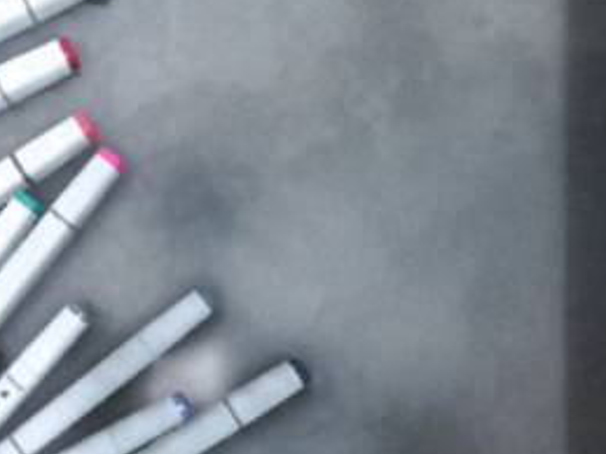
Question: what depth is the surface at 94,396 at
A rough figure will do.
Answer: 20 cm or so.

Question: Tell me the distance from the viewpoint to the surface at 36,118. A rough figure will do.
Answer: Close to 23 cm.

Question: Depth to the surface at 101,83, please. A rough figure will do.
Answer: About 24 cm from the camera.

Question: How far is the surface at 551,441 from where the picture was taken? A rough figure will do.
Answer: The depth is 25 cm.

